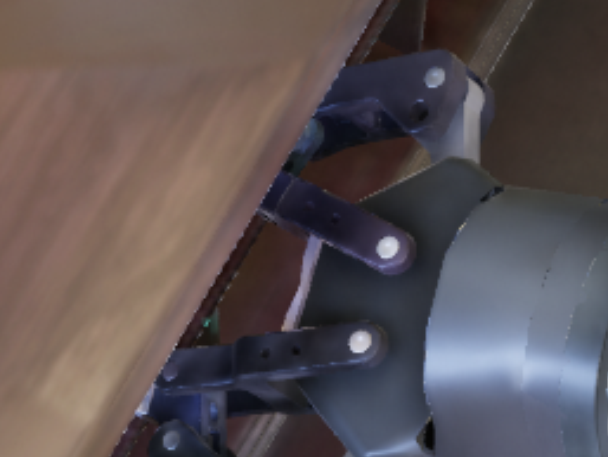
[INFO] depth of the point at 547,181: 125 centimetres
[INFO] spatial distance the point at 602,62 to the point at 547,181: 4 centimetres
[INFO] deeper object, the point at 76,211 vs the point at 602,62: the point at 602,62
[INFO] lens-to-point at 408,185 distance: 105 centimetres
